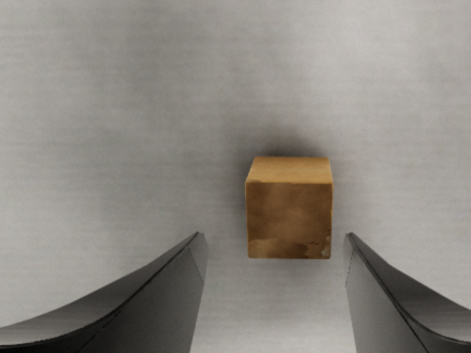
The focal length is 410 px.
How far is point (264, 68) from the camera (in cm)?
15.1
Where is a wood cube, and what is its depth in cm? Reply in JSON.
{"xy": [303, 223], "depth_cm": 14.0}
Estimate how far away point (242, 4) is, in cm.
14.3
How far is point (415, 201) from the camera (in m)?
0.17
